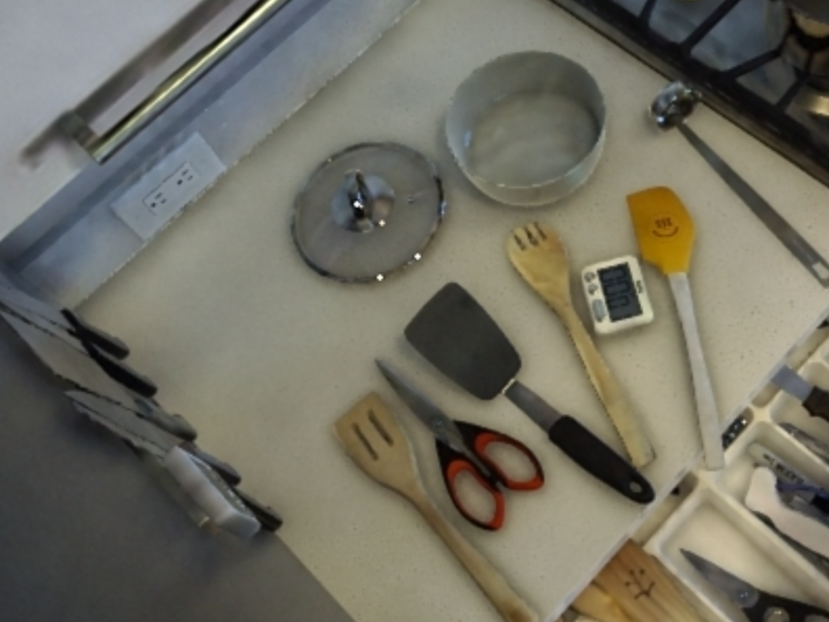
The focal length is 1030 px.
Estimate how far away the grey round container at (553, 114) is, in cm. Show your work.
Real size ≈ 17.8 cm
Edges: (446, 128), (605, 128)
Size in the image = 605 - 446 = 159 px
Distance = focal length * real size / size in the image = 1030 * 17.8 / 159 = 115.3 cm
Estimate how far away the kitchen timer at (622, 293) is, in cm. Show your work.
Real size ≈ 6.0 cm
Edges: (588, 303), (644, 288)
Size in the image = sqrt((644 - 588)^2 + (303 - 288)^2) = 58 px
Distance = focal length * real size / size in the image = 1030 * 6.0 / 58 = 106.6 cm
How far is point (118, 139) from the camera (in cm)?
58.1
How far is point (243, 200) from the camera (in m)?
1.206
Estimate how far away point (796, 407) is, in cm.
116.9
